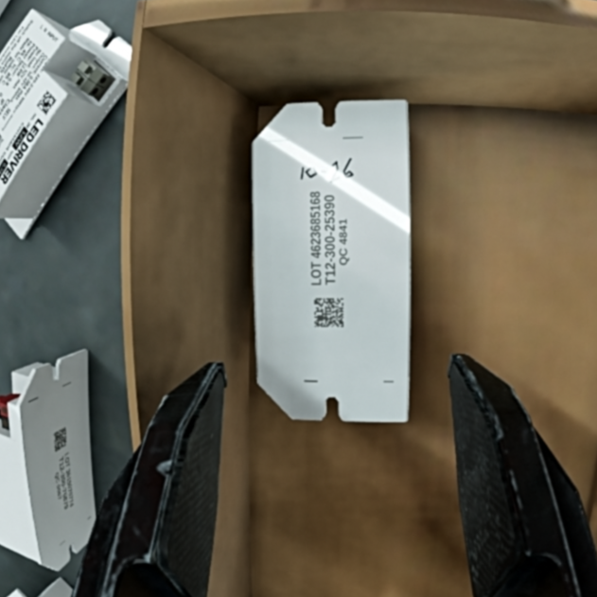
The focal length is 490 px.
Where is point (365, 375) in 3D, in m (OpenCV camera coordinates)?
(0.017, 0.020, 0.125)

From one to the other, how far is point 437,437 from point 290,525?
0.200 ft

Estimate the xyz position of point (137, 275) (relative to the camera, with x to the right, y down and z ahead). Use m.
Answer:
(-0.033, -0.004, 0.097)

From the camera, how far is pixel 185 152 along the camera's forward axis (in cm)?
11.1

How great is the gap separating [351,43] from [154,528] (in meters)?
0.098

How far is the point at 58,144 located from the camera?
149 mm

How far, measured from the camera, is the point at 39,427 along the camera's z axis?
0.146m

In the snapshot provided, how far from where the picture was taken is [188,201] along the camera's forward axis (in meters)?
0.114

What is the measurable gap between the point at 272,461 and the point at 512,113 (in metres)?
0.136

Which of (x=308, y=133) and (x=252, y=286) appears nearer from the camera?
(x=308, y=133)

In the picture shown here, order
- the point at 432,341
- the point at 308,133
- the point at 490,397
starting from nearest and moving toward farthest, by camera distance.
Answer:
1. the point at 490,397
2. the point at 308,133
3. the point at 432,341

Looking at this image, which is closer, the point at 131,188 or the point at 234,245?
the point at 131,188

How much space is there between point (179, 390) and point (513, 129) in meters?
0.118

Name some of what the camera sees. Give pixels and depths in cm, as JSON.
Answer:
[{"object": "small white module", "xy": [25, 495], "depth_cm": 14.1}]

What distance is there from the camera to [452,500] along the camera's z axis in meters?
0.151

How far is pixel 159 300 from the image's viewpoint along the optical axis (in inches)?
4.14

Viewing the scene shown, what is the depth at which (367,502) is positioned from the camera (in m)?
0.157

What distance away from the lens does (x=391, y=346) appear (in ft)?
0.403
